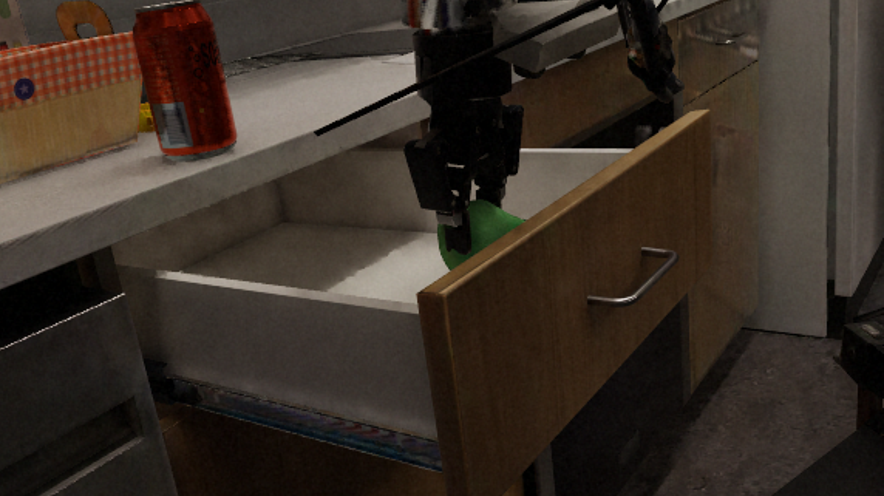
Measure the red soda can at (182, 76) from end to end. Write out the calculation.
Physical size: about 12.2 cm
Edges: (167, 3), (200, 159)
Size in the image = sqrt((200 - 167)^2 + (159 - 3)^2) = 159 px
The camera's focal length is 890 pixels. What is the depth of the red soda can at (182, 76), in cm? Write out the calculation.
Distance from the camera = focal length * physical size / size in the image = 890 * 12.2 / 159 = 68.3 cm
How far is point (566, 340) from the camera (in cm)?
60.5
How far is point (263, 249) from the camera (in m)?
1.023
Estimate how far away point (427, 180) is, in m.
0.670
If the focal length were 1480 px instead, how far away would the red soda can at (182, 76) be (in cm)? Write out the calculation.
Distance from the camera = focal length * physical size / size in the image = 1480 * 12.2 / 159 = 113.6 cm
